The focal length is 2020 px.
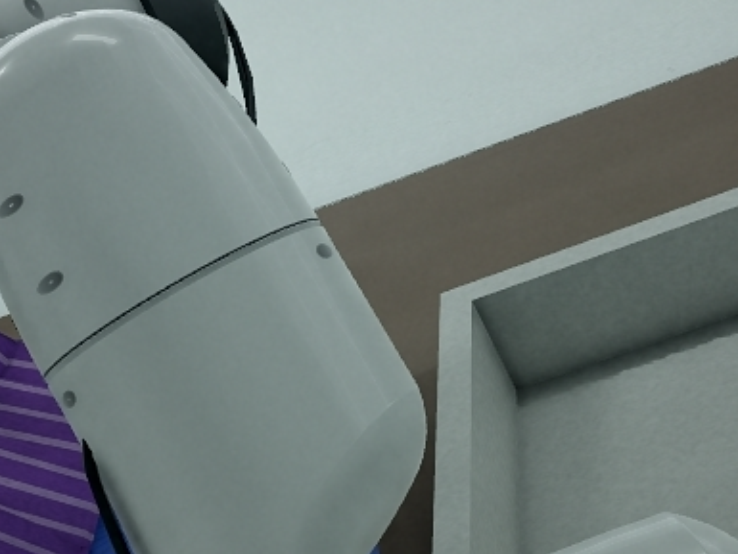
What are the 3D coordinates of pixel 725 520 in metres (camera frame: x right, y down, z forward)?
(0.198, 0.135, 1.118)

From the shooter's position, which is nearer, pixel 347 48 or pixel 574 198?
pixel 574 198

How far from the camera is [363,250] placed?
62.07 inches

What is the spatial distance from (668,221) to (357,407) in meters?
0.629

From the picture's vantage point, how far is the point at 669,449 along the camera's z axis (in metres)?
1.193

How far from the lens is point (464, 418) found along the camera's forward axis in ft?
3.849

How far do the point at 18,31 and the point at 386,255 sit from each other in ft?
2.694

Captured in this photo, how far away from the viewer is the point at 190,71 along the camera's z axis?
69.0 centimetres

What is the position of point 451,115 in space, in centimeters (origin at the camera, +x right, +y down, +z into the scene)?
(7.0, -13.7, 171.3)

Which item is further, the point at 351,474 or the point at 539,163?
the point at 539,163

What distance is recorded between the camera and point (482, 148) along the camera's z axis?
1637mm

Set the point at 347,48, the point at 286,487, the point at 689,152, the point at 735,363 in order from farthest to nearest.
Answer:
1. the point at 347,48
2. the point at 689,152
3. the point at 735,363
4. the point at 286,487

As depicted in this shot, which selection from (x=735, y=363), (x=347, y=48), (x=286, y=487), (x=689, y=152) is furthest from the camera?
(x=347, y=48)

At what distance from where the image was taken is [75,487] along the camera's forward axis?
1223 mm

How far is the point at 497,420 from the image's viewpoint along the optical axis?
1233 mm

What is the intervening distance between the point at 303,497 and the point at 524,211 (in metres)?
0.887

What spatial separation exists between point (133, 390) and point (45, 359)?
0.135 feet

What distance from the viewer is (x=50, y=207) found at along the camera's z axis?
663mm

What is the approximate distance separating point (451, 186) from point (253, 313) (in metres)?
0.953

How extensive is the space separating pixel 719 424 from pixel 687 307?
0.355 feet

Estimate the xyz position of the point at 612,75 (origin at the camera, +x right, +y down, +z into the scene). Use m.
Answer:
(0.200, -0.165, 1.645)

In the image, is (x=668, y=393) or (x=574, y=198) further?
(x=574, y=198)

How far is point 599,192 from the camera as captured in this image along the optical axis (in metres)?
1.491
